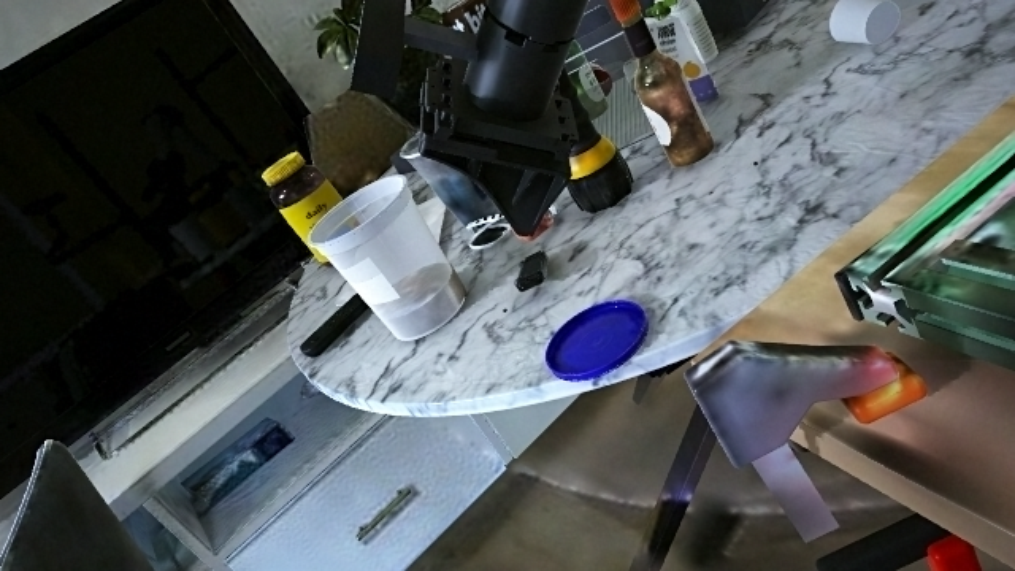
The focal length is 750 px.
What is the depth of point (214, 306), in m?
1.48
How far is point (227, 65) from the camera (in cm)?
146.6
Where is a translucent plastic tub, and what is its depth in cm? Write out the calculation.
Pixel: (422, 294)
Endpoints: (348, 196), (430, 332)
Size in the image = sqrt((430 - 348)^2 + (332 - 196)^2) = 159 px
Real size: about 17.0 cm
Depth = focal length * real size / size in the image = 750 * 17.0 / 159 = 80.2 cm
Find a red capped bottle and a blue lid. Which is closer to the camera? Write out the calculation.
Red capped bottle: pixel (687, 129), depth: about 74.5 cm
Blue lid: pixel (612, 332), depth: about 59.5 cm
Compare the depths: 59.5 < 74.5
Answer: blue lid
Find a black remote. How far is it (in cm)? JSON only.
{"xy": [348, 311], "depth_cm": 88.2}
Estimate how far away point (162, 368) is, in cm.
144.8
